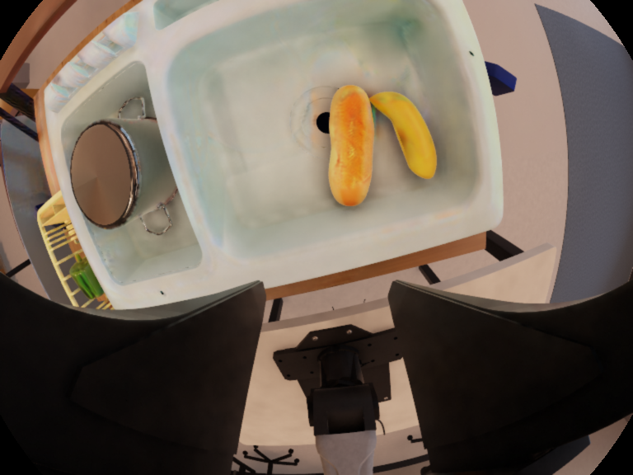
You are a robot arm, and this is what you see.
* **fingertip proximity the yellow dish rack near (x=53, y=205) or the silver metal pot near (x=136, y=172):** the silver metal pot
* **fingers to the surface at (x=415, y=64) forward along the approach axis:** 15.6 cm
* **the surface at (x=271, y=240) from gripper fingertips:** 9.5 cm
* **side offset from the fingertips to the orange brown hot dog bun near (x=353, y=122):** right: 2.2 cm
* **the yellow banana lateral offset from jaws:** right: 6.7 cm
